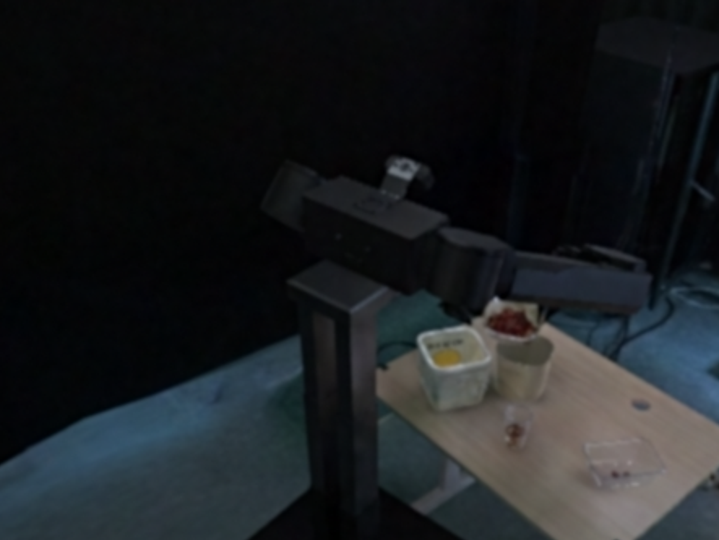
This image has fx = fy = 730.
What depth would a depth sensor at the camera report for the point at (439, 354)? (Unit: meters)

1.90

The clear plastic food box seen at (598, 456) — depth? (Unit: meters)

1.64

How far from the small cream bin seen at (515, 368) is the clear plastic food box seen at (598, 456)? (Unit: meters)

0.30

How far away from the viewer does the point at (331, 414) sit? (Unit: meters)

1.51

